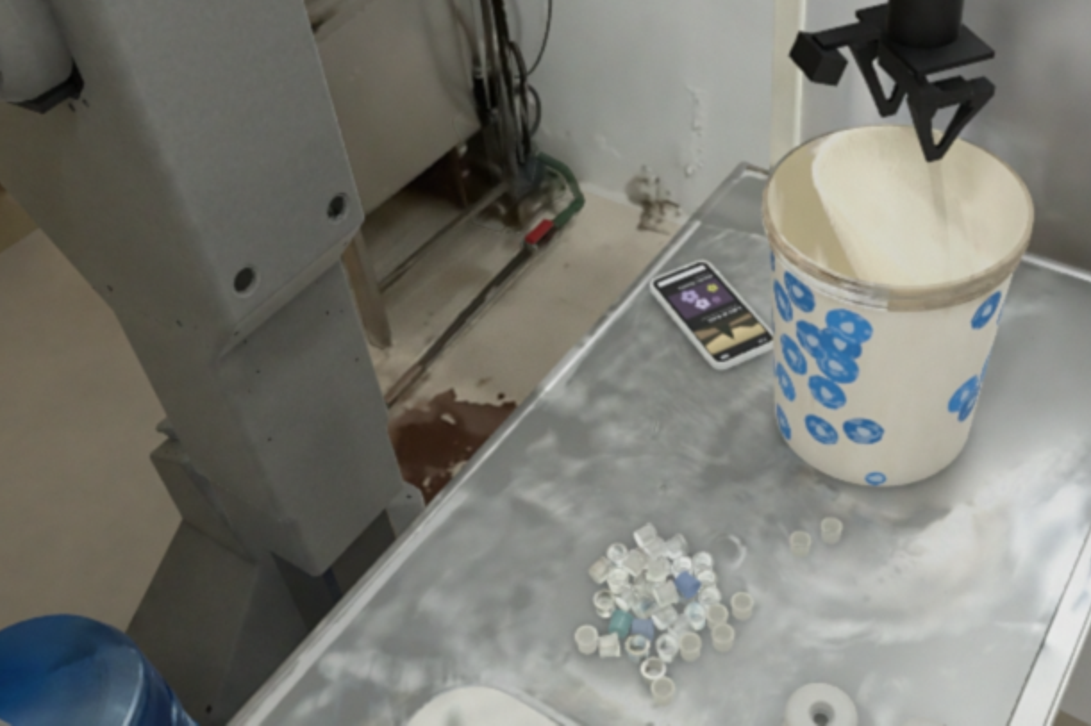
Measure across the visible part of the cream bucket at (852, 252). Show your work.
True span: about 34.3 cm
Edges: (898, 125), (898, 485)
Apparent span = 485 - 125 = 360 px
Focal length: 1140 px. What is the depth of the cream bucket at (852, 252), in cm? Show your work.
Distance from the camera = focal length * true span / apparent span = 1140 * 34.3 / 360 = 108.6 cm
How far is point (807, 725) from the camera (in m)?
0.889
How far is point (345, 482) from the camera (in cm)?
136.9
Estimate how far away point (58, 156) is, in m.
1.017
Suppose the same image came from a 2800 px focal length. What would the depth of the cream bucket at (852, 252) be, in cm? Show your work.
Distance from the camera = focal length * true span / apparent span = 2800 * 34.3 / 360 = 266.8 cm
